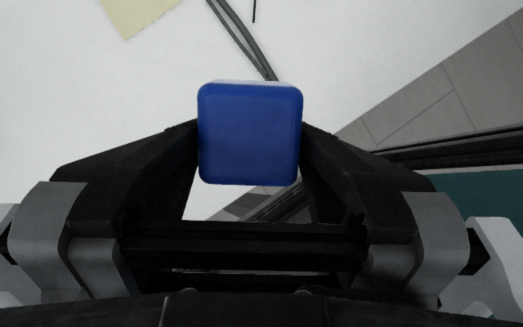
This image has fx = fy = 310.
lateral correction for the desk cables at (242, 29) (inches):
0.7 to the left
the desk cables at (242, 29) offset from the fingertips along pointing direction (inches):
10.1
